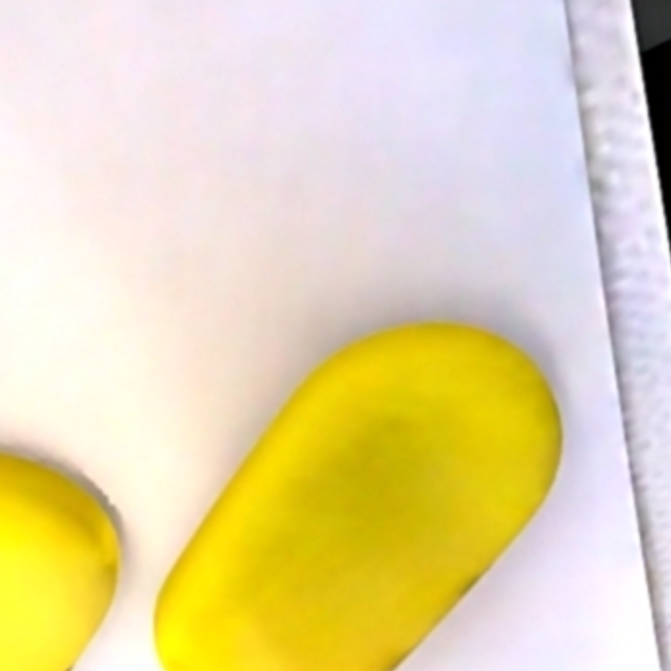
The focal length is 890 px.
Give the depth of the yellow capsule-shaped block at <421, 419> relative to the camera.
11.7cm.
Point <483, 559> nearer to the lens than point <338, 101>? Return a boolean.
False
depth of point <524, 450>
12.2cm.
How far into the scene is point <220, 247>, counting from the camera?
11.2cm.
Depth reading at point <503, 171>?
11.1cm.
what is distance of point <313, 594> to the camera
13.0cm.
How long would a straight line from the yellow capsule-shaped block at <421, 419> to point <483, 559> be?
2.9cm.
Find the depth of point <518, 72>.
10.5cm.
